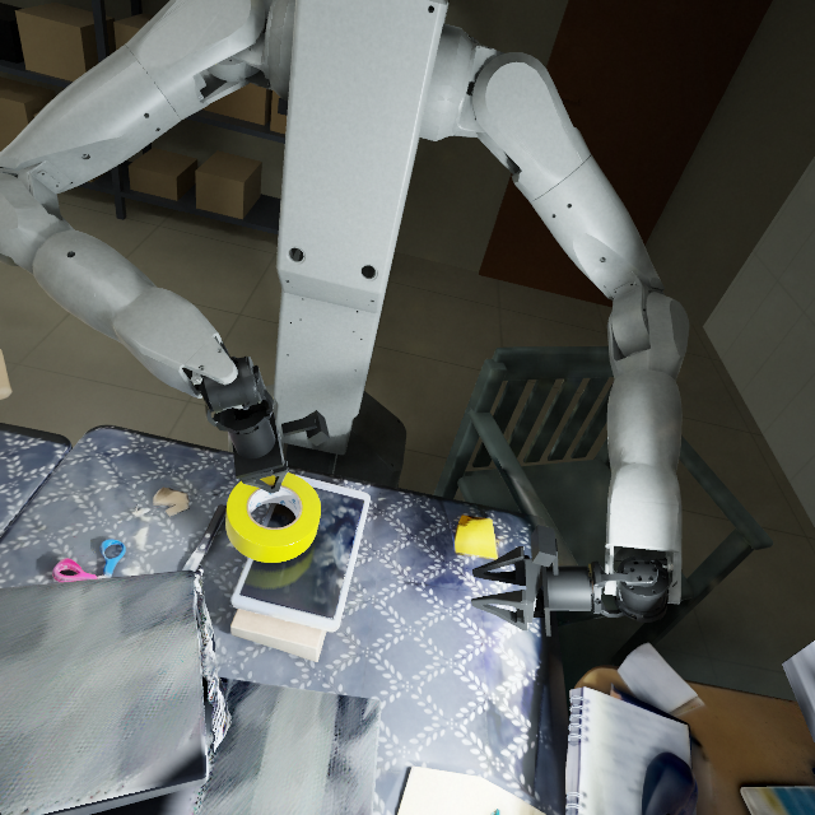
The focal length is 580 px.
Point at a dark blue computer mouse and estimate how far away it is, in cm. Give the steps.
Position in the image: (680, 791)
Edge pixels: (643, 783), (696, 783)
Size in the image = 696 - 643 = 53 px
Actual size ≈ 6.0 cm
Depth = focal length × actual size / size in the image = 580 × 6.0 / 53 = 65.7 cm
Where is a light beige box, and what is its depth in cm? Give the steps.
Position in the image: (261, 633)
Edge pixels: (231, 624), (322, 646)
Size in the image = √((322 - 231)² + (646 - 624)²) = 94 px
Actual size ≈ 12.8 cm
Depth = focal length × actual size / size in the image = 580 × 12.8 / 94 = 79.0 cm
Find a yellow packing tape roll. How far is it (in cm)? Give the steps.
Position in the image: (237, 518)
Edge pixels: (225, 528), (320, 510)
Size in the image = √((320 - 225)² + (528 - 510)²) = 97 px
Actual size ≈ 13.9 cm
Depth = focal length × actual size / size in the image = 580 × 13.9 / 97 = 83.1 cm
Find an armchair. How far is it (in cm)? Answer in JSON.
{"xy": [577, 484], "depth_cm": 160.2}
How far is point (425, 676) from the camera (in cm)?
83.0
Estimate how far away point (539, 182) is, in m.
0.89
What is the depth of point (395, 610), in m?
0.90
